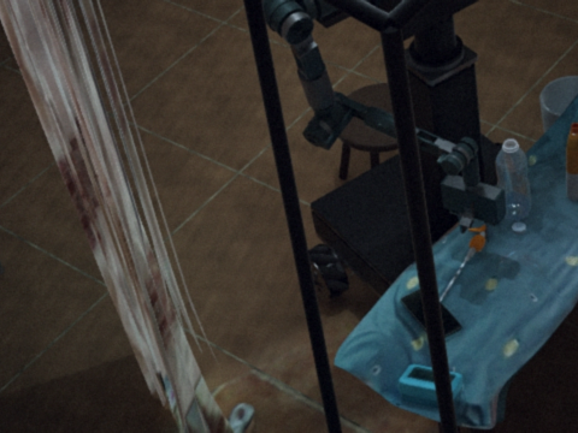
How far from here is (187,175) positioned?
14.838 feet

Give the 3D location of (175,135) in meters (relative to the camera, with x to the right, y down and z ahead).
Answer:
(-0.386, -0.276, 4.679)

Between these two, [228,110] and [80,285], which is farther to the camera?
[228,110]

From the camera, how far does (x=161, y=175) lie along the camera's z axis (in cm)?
454.3

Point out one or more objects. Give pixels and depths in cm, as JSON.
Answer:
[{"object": "large clear plastic bottle", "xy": [517, 164], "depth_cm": 336.4}]

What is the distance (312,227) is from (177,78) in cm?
95.9

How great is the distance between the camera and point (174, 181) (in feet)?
14.803

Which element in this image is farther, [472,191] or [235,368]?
[235,368]

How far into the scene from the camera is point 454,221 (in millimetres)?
3692

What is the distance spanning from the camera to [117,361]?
3986 millimetres

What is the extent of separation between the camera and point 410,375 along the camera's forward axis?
10.297 ft

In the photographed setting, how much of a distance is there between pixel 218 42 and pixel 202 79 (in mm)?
214

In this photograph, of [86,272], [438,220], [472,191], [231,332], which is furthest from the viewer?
[86,272]

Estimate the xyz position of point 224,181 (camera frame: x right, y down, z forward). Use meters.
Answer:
(-0.209, -0.115, 4.472)

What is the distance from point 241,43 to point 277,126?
2384 millimetres

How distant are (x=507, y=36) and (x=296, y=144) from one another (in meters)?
0.861

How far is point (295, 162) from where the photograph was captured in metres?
4.480

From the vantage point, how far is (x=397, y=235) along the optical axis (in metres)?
3.789
